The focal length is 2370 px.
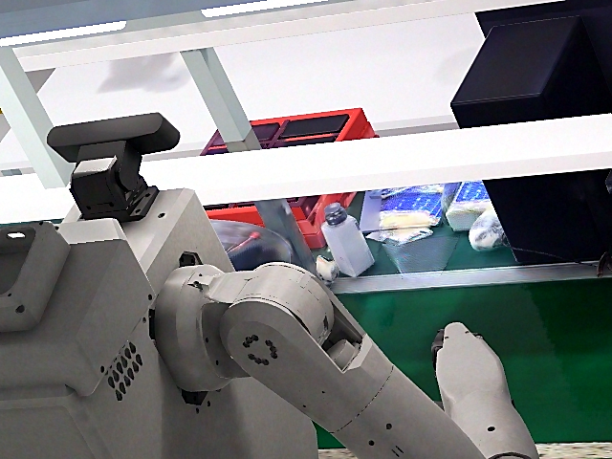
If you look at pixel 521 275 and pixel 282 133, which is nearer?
pixel 521 275

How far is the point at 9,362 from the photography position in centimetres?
271.3

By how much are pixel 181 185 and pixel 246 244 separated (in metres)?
0.590

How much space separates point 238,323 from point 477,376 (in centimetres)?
51.8

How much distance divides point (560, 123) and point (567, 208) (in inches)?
28.73

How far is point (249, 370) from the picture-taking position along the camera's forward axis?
2.850 metres

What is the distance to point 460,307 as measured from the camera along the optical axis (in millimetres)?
3997

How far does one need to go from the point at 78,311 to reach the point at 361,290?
150.3 cm

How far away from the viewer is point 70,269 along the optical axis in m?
2.743

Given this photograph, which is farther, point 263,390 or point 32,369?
point 263,390

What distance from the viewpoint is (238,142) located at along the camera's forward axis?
158.66 inches

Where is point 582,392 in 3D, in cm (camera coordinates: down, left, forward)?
(25.4, -43.1, 368.6)

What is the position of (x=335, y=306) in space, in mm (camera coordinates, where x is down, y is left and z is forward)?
(93, -35, 2864)

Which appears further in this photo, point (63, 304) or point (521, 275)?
point (521, 275)

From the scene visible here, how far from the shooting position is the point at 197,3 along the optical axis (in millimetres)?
2843

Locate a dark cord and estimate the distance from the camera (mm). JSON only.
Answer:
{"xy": [606, 254], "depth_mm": 3929}

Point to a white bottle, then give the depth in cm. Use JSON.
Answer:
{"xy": [355, 260], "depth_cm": 417.1}

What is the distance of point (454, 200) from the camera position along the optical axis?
164.99 inches

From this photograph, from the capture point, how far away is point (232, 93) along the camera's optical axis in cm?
400.3
